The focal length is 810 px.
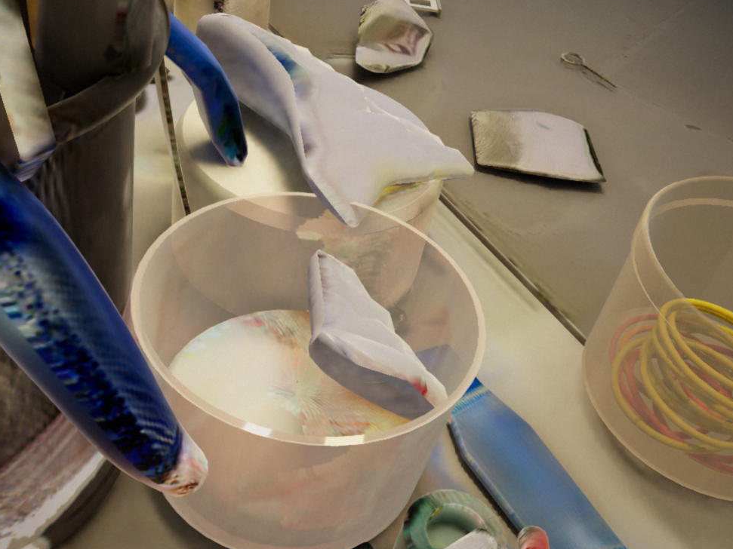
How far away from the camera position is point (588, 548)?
17.0 cm

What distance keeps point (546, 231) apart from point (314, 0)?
0.533ft

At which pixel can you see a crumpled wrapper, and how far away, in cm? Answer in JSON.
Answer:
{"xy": [401, 44], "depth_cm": 31.6}

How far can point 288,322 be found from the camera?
0.186m

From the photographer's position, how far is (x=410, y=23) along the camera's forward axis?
320 millimetres

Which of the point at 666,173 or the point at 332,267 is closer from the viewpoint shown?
the point at 332,267

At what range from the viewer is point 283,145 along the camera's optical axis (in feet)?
0.655

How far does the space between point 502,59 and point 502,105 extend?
0.040 metres

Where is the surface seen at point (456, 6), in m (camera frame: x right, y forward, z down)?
(0.041, 0.373, -0.124)

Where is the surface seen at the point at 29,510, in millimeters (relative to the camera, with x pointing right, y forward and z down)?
(-58, 140, 41)

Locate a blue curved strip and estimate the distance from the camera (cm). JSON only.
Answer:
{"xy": [217, 114], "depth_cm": 17.8}

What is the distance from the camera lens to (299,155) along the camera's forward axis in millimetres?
173

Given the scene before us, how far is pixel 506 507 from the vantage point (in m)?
0.175

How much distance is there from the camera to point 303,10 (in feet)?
1.118

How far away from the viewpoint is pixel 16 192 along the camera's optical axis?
87 mm

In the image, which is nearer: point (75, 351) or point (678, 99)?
point (75, 351)

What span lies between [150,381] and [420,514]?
66 mm

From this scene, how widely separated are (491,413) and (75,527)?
0.309ft

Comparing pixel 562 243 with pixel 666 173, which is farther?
pixel 666 173
